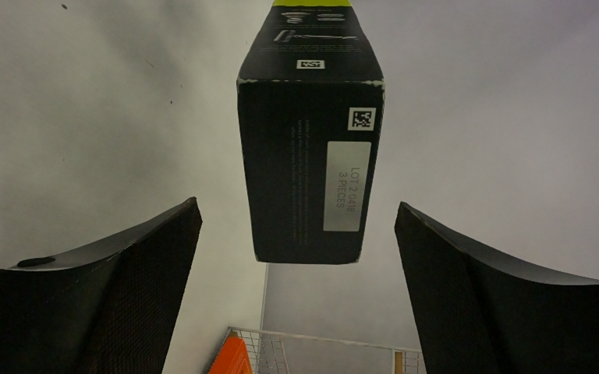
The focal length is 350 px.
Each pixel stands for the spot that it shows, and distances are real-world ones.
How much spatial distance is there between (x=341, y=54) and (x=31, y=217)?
244 mm

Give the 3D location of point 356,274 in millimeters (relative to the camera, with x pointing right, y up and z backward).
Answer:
(109, -169, -669)

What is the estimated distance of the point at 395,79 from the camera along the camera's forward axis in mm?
785

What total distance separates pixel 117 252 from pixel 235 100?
50.0 cm

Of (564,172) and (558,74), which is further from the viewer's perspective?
(558,74)

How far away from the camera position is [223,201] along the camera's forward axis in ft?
1.69

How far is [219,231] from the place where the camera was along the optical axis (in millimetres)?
503

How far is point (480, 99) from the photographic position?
0.72 metres

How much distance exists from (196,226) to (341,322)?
568 mm

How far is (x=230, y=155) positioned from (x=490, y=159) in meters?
0.50

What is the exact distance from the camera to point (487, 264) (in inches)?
3.21

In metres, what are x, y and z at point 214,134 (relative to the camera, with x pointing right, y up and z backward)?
(-0.121, 0.075, -0.494)

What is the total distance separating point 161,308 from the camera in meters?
0.11

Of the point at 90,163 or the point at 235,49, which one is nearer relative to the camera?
the point at 90,163

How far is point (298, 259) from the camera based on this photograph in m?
0.18

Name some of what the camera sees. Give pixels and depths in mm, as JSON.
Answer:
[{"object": "white wire shelf", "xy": [377, 346], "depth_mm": 459}]

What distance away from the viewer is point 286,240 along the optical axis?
0.17 m

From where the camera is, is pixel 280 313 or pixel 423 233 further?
pixel 280 313
